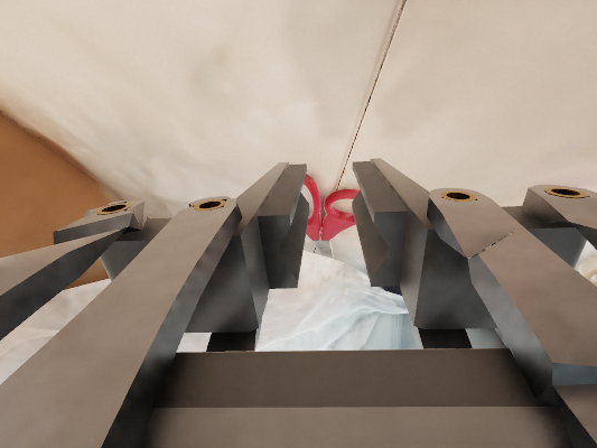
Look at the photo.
Prompt: How far is the red scissors located at x=328, y=231 from me, looking through this camera?
Response: about 227 millimeters

Prompt: How far does the red scissors located at x=328, y=231 sit from the point at x=76, y=195?
Response: about 208 millimeters

Prompt: how far away is the point at x=54, y=316 from the point at x=391, y=285
Response: about 226 millimeters

Prompt: Please give distance of the point at x=350, y=280 from the point at x=423, y=381.
Response: about 265 millimeters

Prompt: How much distance separates the camera from the point at x=76, y=195?
Response: about 225 millimeters

